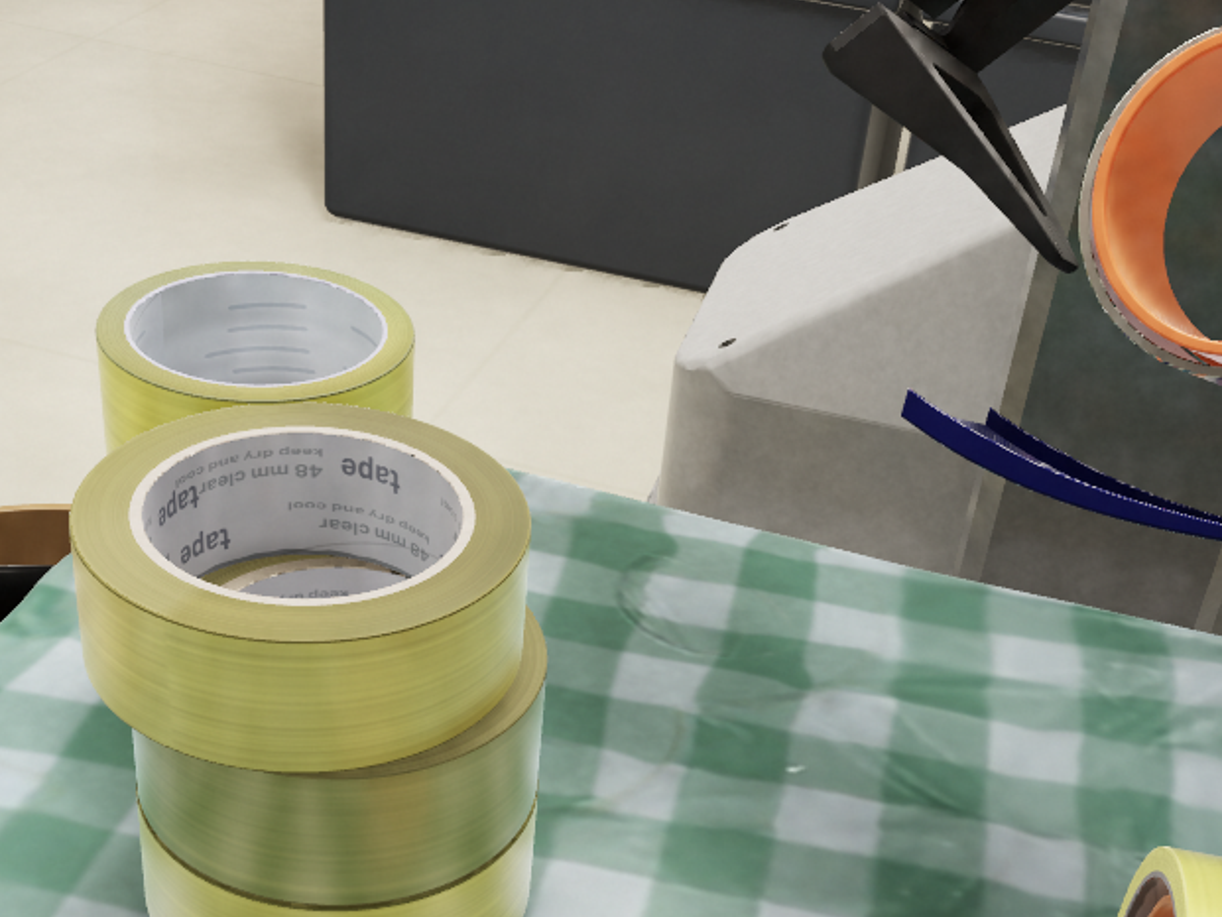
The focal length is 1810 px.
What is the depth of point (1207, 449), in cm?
80.6
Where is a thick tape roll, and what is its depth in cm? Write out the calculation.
Pixel: (424, 691)
Endpoints: (75, 587), (527, 587)
Apparent size = 527 - 75 = 452 px
Physical size: about 10.8 cm
Depth = focal length * physical size / apparent size = 1810 * 10.8 / 452 = 43.2 cm
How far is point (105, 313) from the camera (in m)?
0.53
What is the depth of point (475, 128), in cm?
188.2
